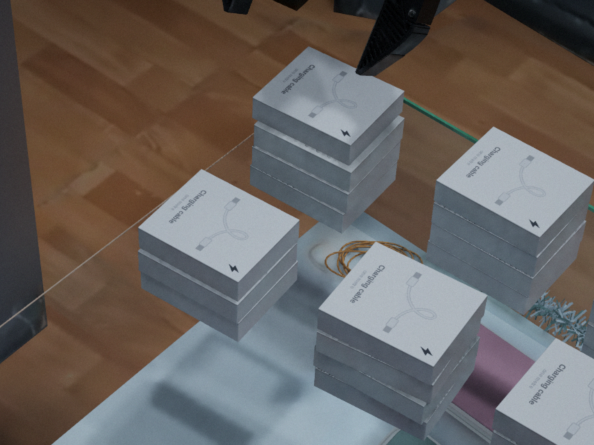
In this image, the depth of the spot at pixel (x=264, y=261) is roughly 104.9 cm.
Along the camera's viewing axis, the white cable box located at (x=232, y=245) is 105.0 cm out.
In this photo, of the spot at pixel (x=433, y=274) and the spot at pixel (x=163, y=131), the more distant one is the spot at pixel (x=163, y=131).
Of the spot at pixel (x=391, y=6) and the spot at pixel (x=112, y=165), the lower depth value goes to the spot at pixel (x=391, y=6).
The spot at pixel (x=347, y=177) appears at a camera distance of 110.2 cm.
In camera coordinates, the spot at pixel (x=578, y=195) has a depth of 106.2 cm.
